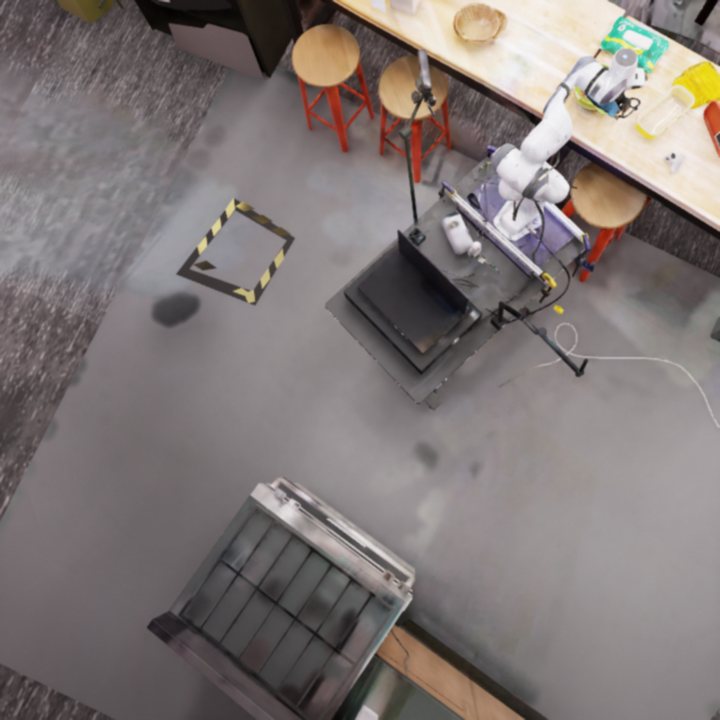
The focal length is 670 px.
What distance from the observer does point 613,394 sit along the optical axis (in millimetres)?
3549

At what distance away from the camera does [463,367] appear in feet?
11.965

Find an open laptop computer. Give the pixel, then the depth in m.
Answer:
(429, 309), 2.778 m

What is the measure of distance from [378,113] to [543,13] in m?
1.255

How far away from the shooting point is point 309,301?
3793 mm

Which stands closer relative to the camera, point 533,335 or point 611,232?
point 611,232

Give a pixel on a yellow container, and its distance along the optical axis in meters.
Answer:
[676, 109], 2.770 meters

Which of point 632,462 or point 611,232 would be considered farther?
point 632,462

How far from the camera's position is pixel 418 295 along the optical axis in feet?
9.165

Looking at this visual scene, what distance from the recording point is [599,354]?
3.591 metres

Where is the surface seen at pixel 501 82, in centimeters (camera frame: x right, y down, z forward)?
(60.6, -119.0, 287.0)

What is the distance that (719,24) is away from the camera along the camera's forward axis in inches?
141.95

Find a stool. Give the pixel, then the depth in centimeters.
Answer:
[337, 52], 332.6 centimeters

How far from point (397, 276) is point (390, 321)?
0.197 metres

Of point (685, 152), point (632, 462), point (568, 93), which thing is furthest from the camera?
point (632, 462)

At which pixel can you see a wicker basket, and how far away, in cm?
[480, 20], 290.4 cm

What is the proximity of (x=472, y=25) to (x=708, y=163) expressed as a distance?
3.776ft

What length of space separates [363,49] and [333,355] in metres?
1.889

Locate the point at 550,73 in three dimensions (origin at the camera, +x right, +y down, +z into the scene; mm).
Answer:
(816, -1225, 2857)

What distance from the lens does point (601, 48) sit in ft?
9.308

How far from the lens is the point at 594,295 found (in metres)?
3.648
